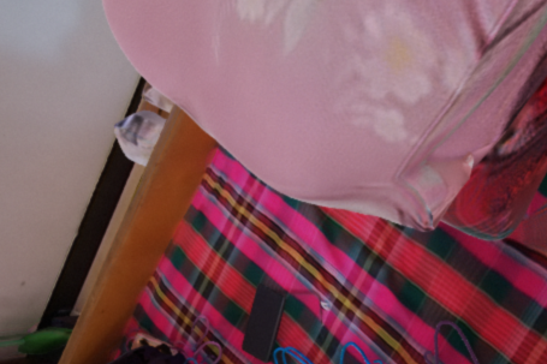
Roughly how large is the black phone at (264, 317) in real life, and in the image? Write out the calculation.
Real span ≈ 14.5 cm
Opposite edges: (255, 357), (272, 289)
Span in pixels = √((272 − 255)² + (357 − 289)²) = 70 px
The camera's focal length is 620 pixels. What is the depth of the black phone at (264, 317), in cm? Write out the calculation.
Distance from the camera = focal length × real span / span in pixels = 620 × 14.5 / 70 = 128.4 cm
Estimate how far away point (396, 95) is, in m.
0.66
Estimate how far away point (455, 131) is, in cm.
72.7
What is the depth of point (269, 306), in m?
1.24
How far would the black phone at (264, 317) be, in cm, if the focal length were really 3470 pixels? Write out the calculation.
Distance from the camera = focal length × real span / span in pixels = 3470 × 14.5 / 70 = 718.8 cm
